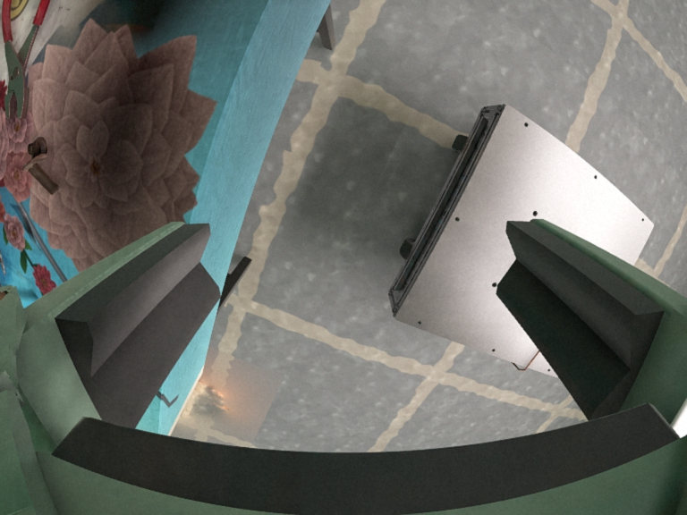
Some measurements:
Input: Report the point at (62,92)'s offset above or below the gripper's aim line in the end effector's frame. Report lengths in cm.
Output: In the tool frame, the vertical correction needed to align with the point at (62,92) is 9.4 centimetres up.
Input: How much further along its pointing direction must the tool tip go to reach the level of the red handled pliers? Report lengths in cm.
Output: Around 13.7 centimetres to go.
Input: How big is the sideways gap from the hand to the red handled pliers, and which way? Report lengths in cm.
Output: My estimate is 32.0 centimetres to the left.
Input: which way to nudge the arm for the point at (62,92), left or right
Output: Left.
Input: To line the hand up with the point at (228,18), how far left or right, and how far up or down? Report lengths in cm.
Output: About 8.9 centimetres to the left and 12.2 centimetres up.
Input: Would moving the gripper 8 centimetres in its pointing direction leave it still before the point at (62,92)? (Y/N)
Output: Y
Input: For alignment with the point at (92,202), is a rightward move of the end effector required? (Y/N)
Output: N
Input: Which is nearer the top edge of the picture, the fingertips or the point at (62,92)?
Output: The point at (62,92) is nearer the top of the picture than the fingertips.
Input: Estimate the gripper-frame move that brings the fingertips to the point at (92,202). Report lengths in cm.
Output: Measured from the fingertips in the tool frame, the point at (92,202) lies 22.9 centimetres to the left, 1.1 centimetres down and 14.8 centimetres forward.
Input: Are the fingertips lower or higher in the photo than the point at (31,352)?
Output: In the photo, the fingertips appear higher than the point at (31,352).
